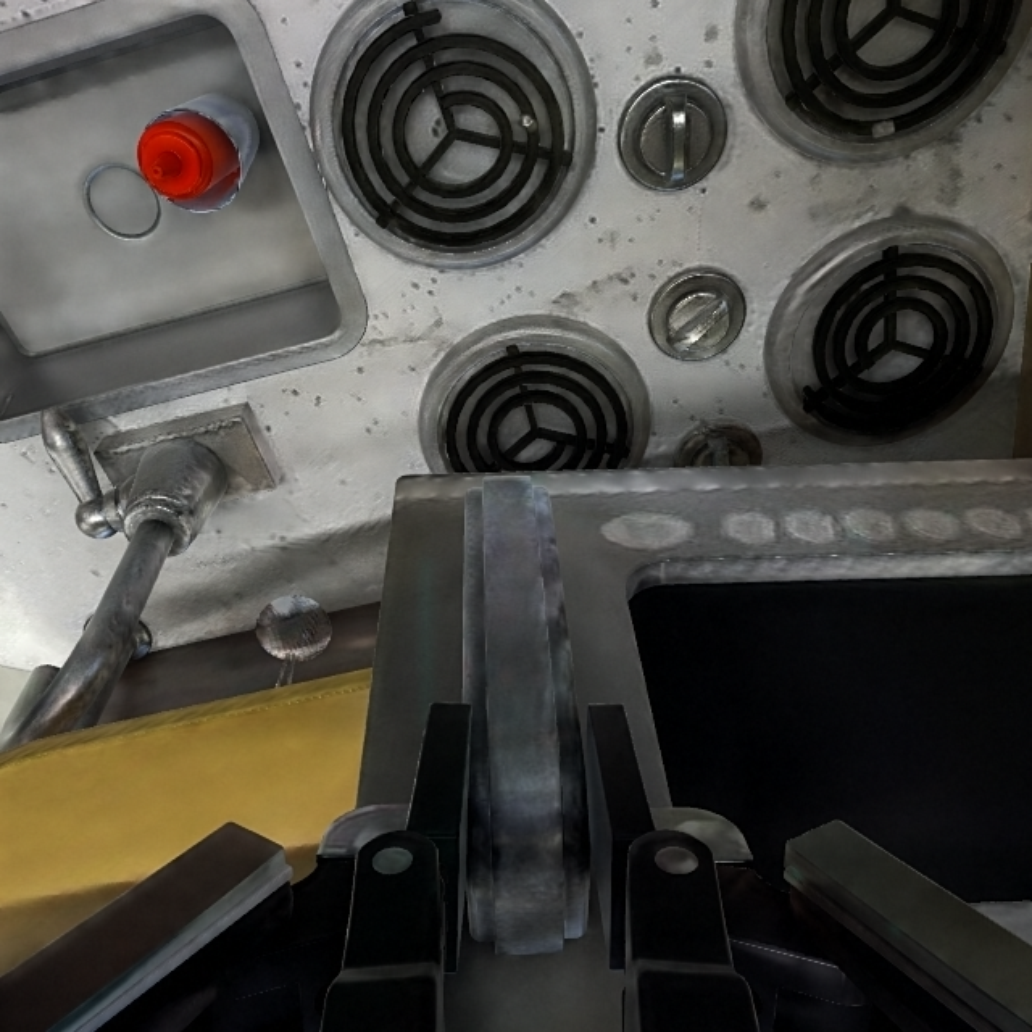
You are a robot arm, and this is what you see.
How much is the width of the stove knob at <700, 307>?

around 1.4 inches

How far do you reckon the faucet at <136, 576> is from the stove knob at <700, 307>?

around 12.3 inches

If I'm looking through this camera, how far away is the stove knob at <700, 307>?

around 18.5 inches

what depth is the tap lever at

around 18.7 inches

